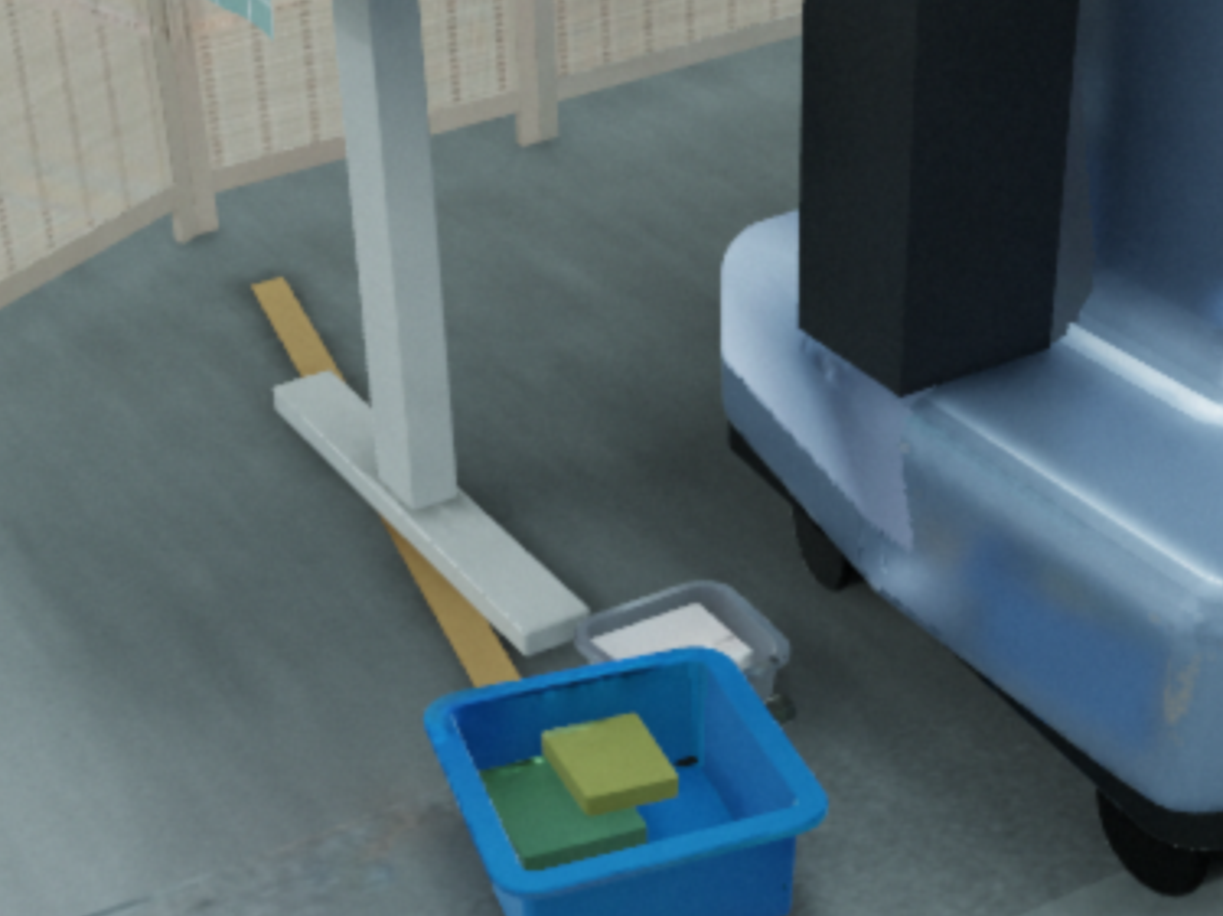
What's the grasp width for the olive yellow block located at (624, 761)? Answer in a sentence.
The true width of the olive yellow block located at (624, 761) is 8cm.

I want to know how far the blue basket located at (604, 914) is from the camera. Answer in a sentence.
The camera's distance to the blue basket located at (604, 914) comes out to 176cm.

